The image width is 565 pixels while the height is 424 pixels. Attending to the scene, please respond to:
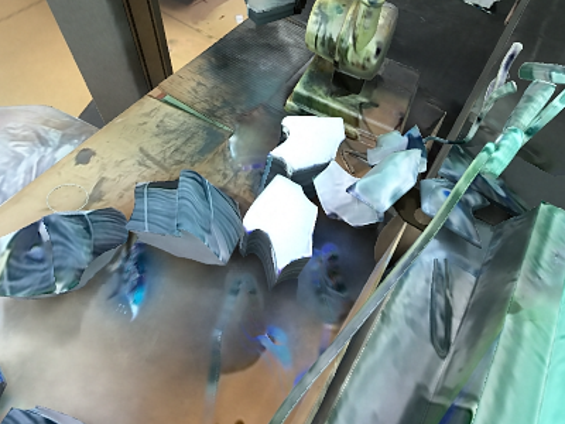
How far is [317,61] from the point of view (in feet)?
2.510

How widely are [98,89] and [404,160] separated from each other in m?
0.876

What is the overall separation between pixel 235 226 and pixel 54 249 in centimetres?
22.8

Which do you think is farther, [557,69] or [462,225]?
[462,225]

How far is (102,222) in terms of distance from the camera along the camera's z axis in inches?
20.35

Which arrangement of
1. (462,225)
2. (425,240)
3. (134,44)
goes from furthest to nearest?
(134,44), (462,225), (425,240)

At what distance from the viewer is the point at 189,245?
19.90 inches

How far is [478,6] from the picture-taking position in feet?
3.423

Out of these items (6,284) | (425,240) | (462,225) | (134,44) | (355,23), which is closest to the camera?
(425,240)

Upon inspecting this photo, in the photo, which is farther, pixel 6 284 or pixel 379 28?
pixel 379 28

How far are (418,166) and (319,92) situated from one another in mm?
340

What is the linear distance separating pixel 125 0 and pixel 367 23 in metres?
0.543

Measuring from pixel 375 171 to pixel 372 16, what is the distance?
27.5cm

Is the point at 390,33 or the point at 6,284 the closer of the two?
the point at 6,284

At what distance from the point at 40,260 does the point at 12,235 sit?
4.7 cm

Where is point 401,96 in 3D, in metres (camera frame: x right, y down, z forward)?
(0.250, -0.236, 0.735)

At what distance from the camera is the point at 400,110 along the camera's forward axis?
0.714 metres

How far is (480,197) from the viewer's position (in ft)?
1.433

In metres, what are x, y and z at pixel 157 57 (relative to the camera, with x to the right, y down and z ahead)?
(-0.324, -0.407, 1.001)

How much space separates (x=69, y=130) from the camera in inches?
27.63

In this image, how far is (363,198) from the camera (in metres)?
0.438

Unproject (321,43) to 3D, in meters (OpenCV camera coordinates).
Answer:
(0.073, -0.299, 0.651)

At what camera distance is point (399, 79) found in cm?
76.1
